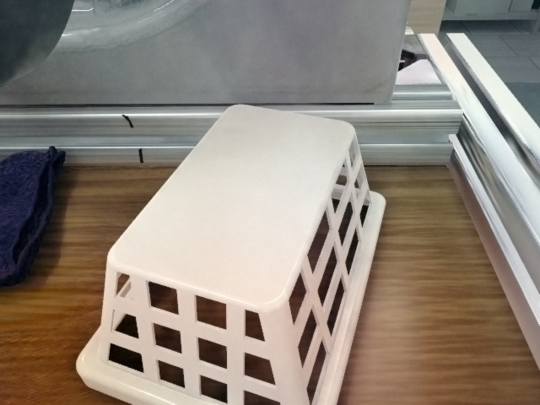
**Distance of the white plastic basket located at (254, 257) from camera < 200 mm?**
Yes

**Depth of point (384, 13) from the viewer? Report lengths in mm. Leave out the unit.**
230

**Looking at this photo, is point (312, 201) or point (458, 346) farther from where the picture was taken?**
point (458, 346)

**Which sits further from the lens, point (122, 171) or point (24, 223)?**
point (122, 171)

